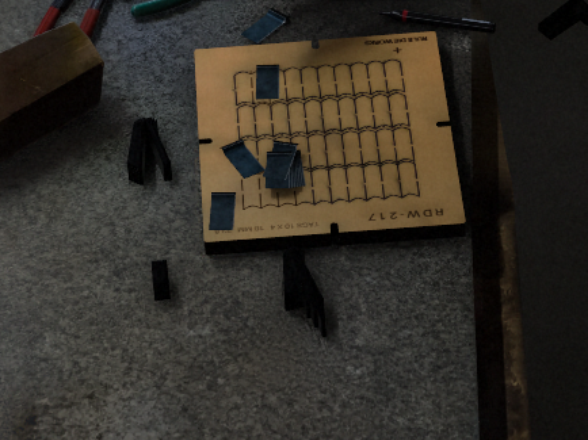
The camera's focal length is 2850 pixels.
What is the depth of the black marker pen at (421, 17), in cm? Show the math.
True size ≈ 12.6 cm
Edge pixels: (378, 12), (495, 28)
Size in the image = √((495 − 378)² + (28 − 12)²) = 118 px
Depth = focal length × true size / size in the image = 2850 × 12.6 / 118 = 304.3 cm
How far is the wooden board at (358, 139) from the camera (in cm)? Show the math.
True size ≈ 25.1 cm
Edge pixels: (199, 152), (450, 133)
Size in the image = √((450 − 199)² + (152 − 133)²) = 252 px
Depth = focal length × true size / size in the image = 2850 × 25.1 / 252 = 283.9 cm
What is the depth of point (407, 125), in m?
2.843
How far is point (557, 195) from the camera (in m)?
4.217
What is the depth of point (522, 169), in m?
4.264
